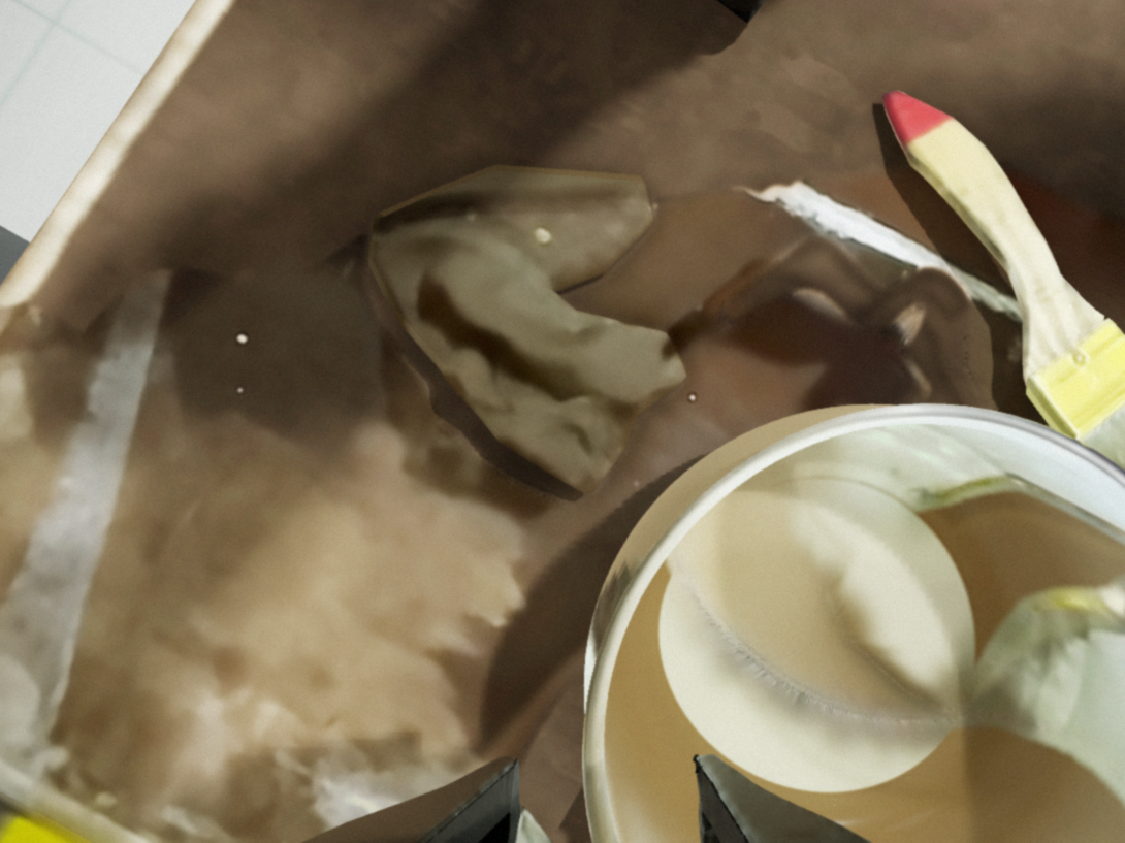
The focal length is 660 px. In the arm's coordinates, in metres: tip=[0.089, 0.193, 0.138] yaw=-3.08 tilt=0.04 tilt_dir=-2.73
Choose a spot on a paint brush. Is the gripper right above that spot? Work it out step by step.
Paint brush: pixel (1092, 381)
Going straight down, the gripper lands at: (612, 637)
Gap right in the picture ≈ 0.182 m
Gap up in the picture ≈ 0.095 m
Picture right, in the arm's axes = (cos(yaw), sin(yaw)) = (cos(-3.08), sin(-3.08)) = (-0.998, -0.062)
Picture up, in the arm's axes = (-sin(yaw), cos(yaw)) = (0.062, -0.998)
Move = gap right × picture right + gap up × picture up = 0.182 × (-0.998, -0.062) + 0.095 × (0.062, -0.998) = (-0.176, -0.106) m
Goal = tip + move = (0.089, 0.193) + (-0.176, -0.106) = (-0.087, 0.087) m
Distance to move = √((-0.176)² + (-0.106)²) = 0.205 m
Lined up (within 0.02 m)? 0.205 ≥ 0.02, so no
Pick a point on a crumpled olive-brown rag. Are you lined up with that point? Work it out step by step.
Crumpled olive-brown rag: pixel (521, 236)
Going straight down, the gripper lands at: (612, 637)
Gap right in the picture ≈ -0.035 m
Gap up in the picture ≈ 0.148 m
Picture right, in the arm's axes = (cos(yaw), sin(yaw)) = (cos(-3.08), sin(-3.08)) = (-0.998, -0.062)
Picture up, in the arm's axes = (-sin(yaw), cos(yaw)) = (0.062, -0.998)
Move = gap right × picture right + gap up × picture up = -0.035 × (-0.998, -0.062) + 0.148 × (0.062, -0.998) = (0.044, -0.146) m
Goal = tip + move = (0.089, 0.193) + (0.044, -0.146) = (0.133, 0.047) m
Distance to move = √(0.044² + (-0.146)²) = 0.152 m
Lined up (within 0.02 m)? 0.152 ≥ 0.02, so no
